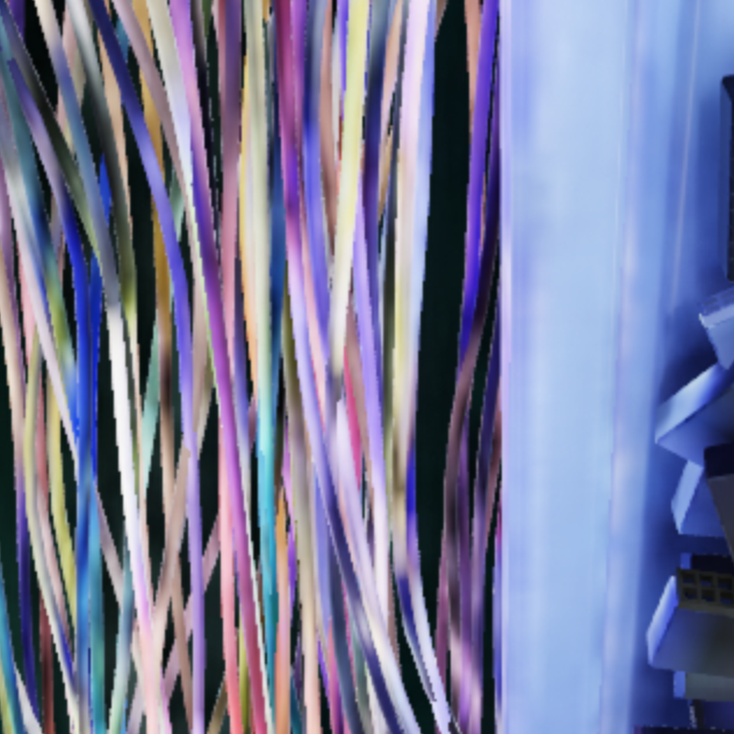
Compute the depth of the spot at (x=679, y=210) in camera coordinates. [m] about 0.164 m
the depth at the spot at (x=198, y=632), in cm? about 18.4 cm
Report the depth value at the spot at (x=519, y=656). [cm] about 17.0 cm
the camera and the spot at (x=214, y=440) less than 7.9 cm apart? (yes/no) no
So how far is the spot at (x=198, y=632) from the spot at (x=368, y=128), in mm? about 71 mm
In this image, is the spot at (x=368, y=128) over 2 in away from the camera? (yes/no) yes
